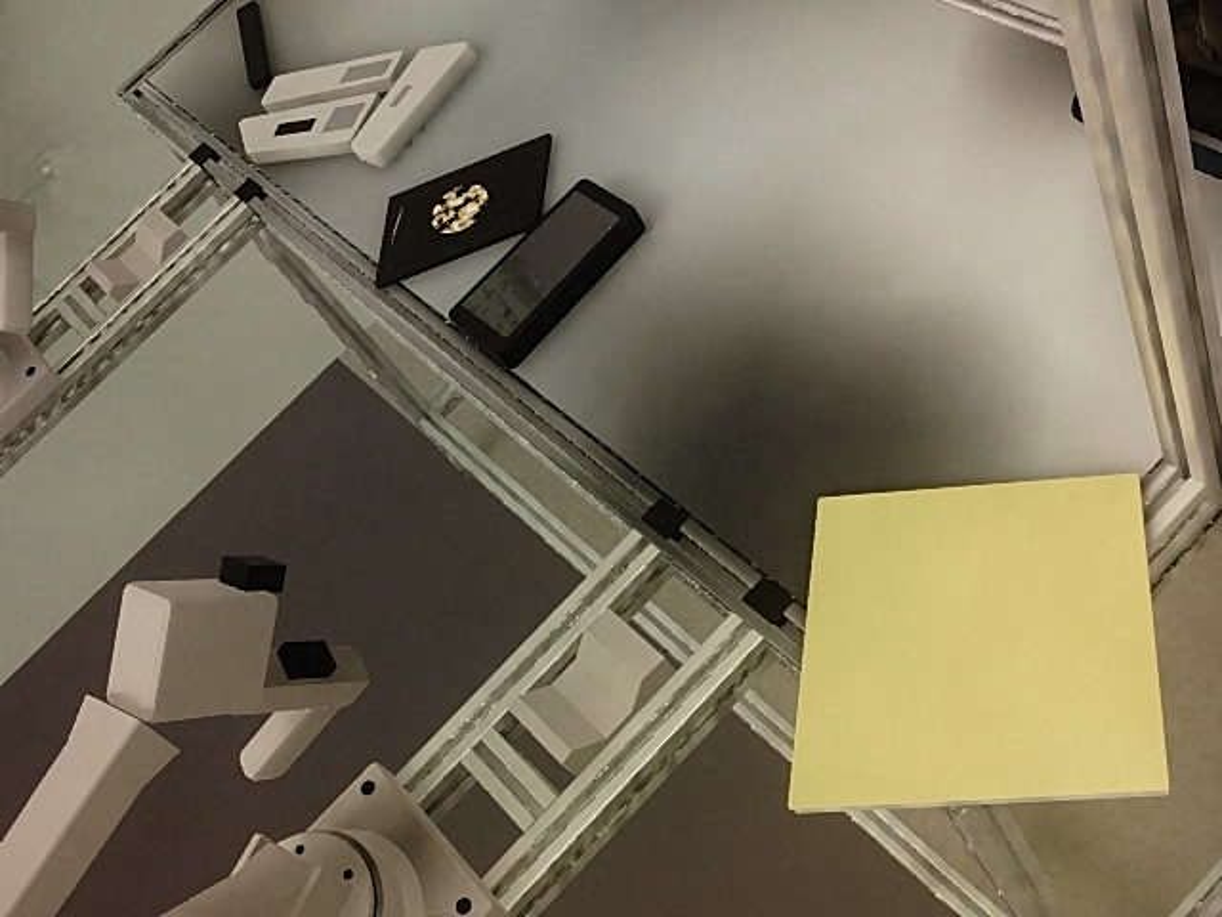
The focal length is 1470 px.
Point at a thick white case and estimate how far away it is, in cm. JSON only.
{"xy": [411, 102], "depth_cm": 131.1}
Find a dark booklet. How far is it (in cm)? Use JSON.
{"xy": [464, 199], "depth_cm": 122.7}
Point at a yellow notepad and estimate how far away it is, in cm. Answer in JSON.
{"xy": [1051, 650], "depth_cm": 80.5}
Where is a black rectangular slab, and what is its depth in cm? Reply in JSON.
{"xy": [589, 220], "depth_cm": 112.6}
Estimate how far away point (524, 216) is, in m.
1.185
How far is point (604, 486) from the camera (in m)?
1.009
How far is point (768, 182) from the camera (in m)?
1.104
